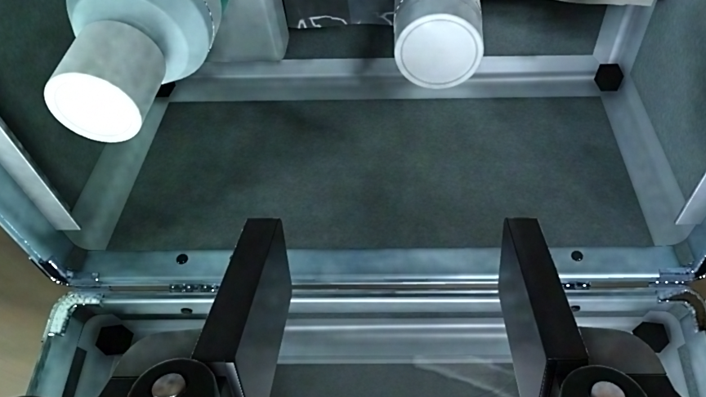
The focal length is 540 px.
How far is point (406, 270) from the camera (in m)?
0.207
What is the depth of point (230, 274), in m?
0.097
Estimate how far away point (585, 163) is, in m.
0.241
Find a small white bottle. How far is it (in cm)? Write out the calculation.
Location: (430, 6)
Edges: (393, 19), (482, 16)
Apparent size = sqrt((482 - 393)**2 + (19 - 16)**2) = 89 px
Real size ~ 3.3 cm
Depth = focal length * real size / apparent size = 540 * 3.3 / 89 = 20.0 cm
